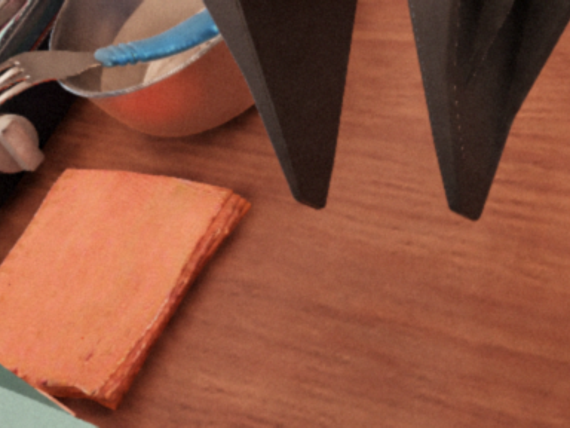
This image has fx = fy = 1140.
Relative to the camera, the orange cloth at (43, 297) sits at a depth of 46.3 centimeters.
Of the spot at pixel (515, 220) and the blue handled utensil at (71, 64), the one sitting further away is the blue handled utensil at (71, 64).
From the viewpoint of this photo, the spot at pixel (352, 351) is 38.0 centimeters away.
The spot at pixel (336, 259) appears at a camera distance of 40.8 centimeters.
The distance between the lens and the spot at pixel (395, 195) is 41.1 centimeters.
